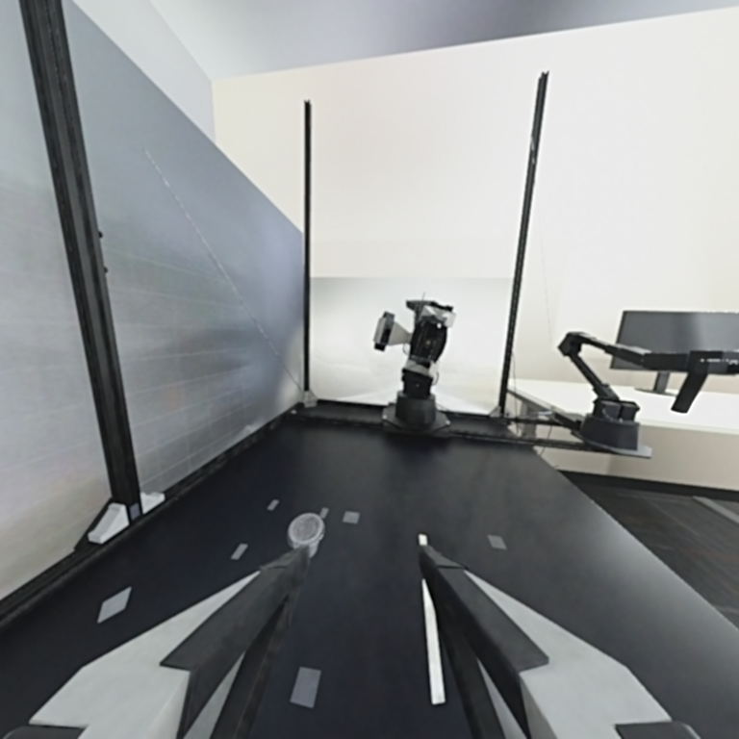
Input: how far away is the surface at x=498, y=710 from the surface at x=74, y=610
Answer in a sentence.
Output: Between the surface at x=74, y=610 and the surface at x=498, y=710, the distance is 405 millimetres.
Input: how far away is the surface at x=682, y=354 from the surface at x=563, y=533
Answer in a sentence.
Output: Between the surface at x=563, y=533 and the surface at x=682, y=354, the distance is 438 millimetres.
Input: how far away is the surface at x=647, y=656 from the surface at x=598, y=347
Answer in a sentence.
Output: Between the surface at x=598, y=347 and the surface at x=647, y=656, the distance is 667 millimetres.
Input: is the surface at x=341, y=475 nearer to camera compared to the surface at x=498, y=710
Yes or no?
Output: No
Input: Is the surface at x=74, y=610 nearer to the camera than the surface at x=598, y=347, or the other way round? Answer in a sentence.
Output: When the surface at x=598, y=347 and the surface at x=74, y=610 are compared by distance to the camera, the closer is the surface at x=74, y=610.
